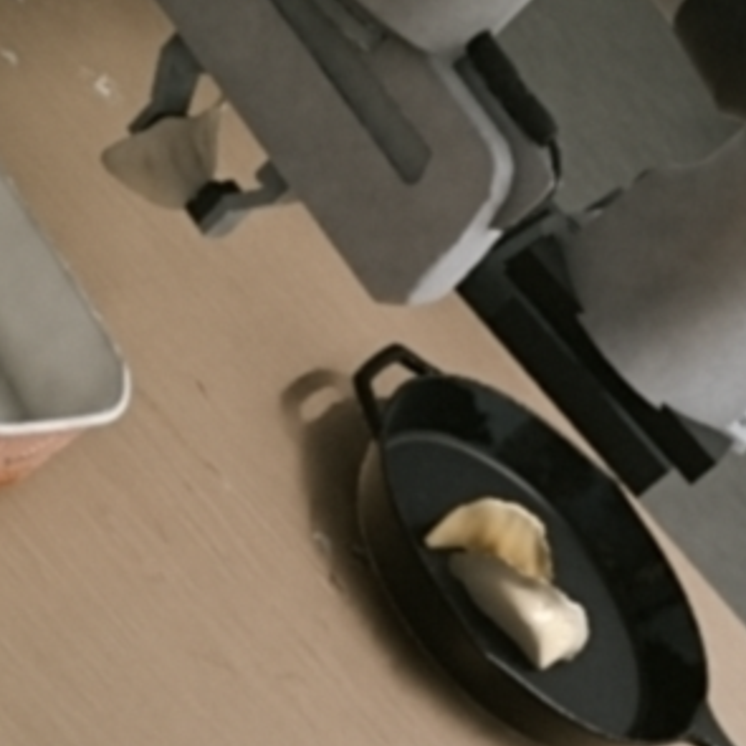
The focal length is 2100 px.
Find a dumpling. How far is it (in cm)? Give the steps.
Location: (152, 165)
Edges: (159, 121), (195, 197)
Size in the image = sqrt((195 - 159)^2 + (197 - 121)^2) = 84 px
Real size ≈ 3.1 cm
Distance from the camera = focal length * real size / size in the image = 2100 * 3.1 / 84 = 77.5 cm
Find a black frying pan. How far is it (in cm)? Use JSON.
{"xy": [458, 436], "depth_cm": 105.9}
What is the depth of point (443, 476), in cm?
103.0
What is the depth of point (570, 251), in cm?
127.3
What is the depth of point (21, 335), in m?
0.814
